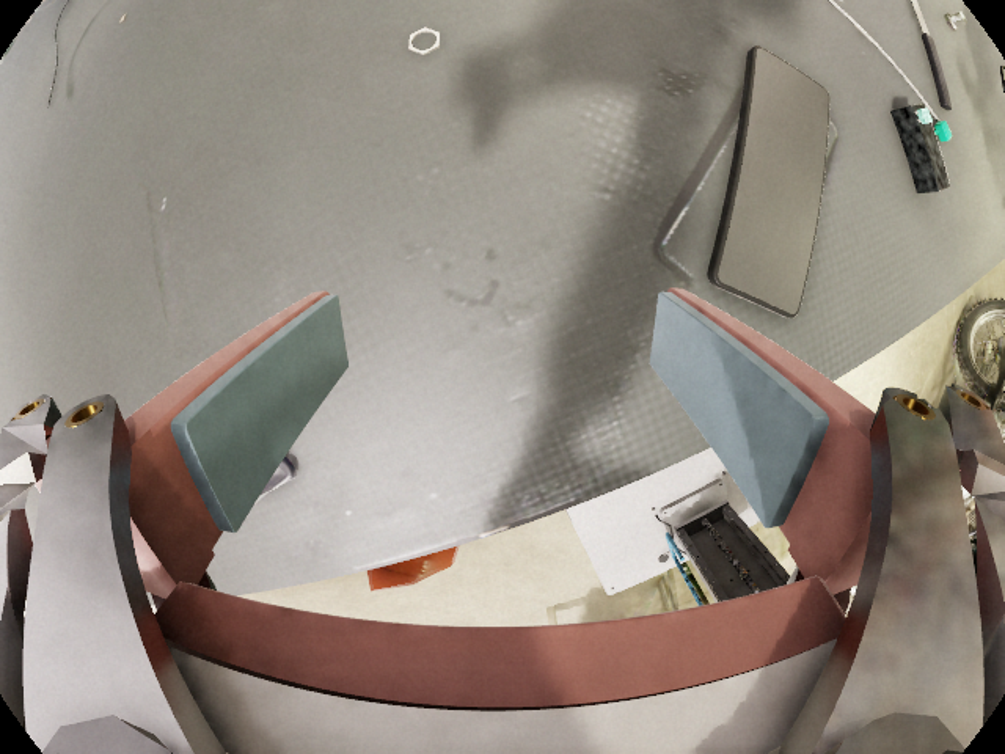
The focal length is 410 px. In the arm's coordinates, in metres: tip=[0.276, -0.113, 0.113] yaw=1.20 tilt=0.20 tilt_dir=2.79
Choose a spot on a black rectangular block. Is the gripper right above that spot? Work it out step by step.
Black rectangular block: at (919, 172)
Going straight down, the gripper lands at: (499, 291)
Error right in the picture ≈ 0.352 m
Error up in the picture ≈ 0.130 m
Picture right, in the arm's axes = (cos(yaw), sin(yaw)) = (cos(1.20), sin(1.20)) = (0.362, 0.932)
Picture up, in the arm's axes = (-sin(yaw), cos(yaw)) = (-0.932, 0.362)
Move = error right × picture right + error up × picture up = 0.352 × (0.362, 0.932) + 0.130 × (-0.932, 0.362) = (0.006, 0.375) m
Target = tip + move = (0.276, -0.113) + (0.006, 0.375) = (0.282, 0.262) m
Distance to move = √(0.006² + 0.375²) = 0.375 m
Lined up (within 0.02 m)? 0.375 ≥ 0.02, so no
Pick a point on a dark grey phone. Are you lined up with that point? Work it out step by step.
Dark grey phone: at (754, 266)
Going straight down, the gripper lands at: (499, 291)
Error right in the picture ≈ 0.153 m
Error up in the picture ≈ 0.022 m
Picture right, in the arm's axes = (cos(yaw), sin(yaw)) = (cos(1.20), sin(1.20)) = (0.362, 0.932)
Picture up, in the arm's axes = (-sin(yaw), cos(yaw)) = (-0.932, 0.362)
Move = error right × picture right + error up × picture up = 0.153 × (0.362, 0.932) + 0.022 × (-0.932, 0.362) = (0.035, 0.151) m
Target = tip + move = (0.276, -0.113) + (0.035, 0.151) = (0.311, 0.038) m
Distance to move = √(0.035² + 0.151²) = 0.155 m
Lined up (within 0.02 m)? 0.155 ≥ 0.02, so no
